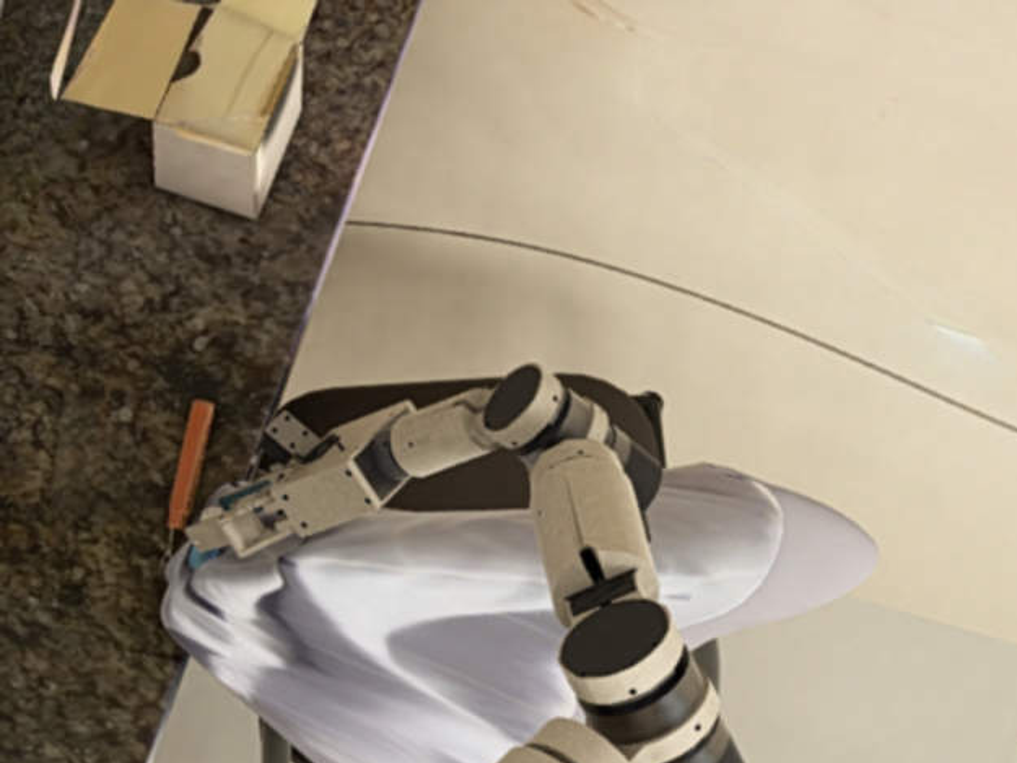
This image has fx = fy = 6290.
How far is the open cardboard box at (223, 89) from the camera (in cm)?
465.3
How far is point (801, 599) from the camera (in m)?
4.422
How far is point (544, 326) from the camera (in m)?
5.153
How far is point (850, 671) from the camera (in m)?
5.401
